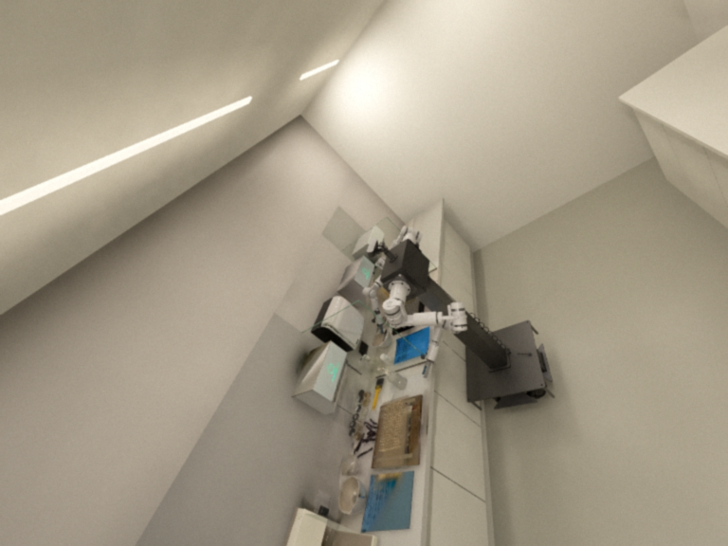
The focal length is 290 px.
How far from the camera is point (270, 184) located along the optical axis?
2462 mm

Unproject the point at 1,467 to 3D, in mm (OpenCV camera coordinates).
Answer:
(-1201, 645, 974)

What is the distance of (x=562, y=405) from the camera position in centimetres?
201.7

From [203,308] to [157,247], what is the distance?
1.355 feet

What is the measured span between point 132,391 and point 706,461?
8.843 feet

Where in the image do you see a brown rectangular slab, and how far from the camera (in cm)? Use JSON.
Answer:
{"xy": [416, 440], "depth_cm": 157.3}

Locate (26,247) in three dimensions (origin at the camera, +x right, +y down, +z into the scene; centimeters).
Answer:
(-108.3, -8.1, 94.3)

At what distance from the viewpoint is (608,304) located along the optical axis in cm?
223.1

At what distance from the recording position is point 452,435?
76.80 inches

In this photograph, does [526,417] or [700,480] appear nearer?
[700,480]

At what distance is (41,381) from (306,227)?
178.2 centimetres

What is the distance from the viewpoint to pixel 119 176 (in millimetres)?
1096

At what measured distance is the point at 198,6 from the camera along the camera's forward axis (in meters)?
0.787

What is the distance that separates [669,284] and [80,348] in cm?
338.7

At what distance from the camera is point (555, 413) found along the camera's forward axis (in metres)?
2.013

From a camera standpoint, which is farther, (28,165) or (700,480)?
(700,480)

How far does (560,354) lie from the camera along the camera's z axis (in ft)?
7.380

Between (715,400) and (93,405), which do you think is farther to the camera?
(715,400)
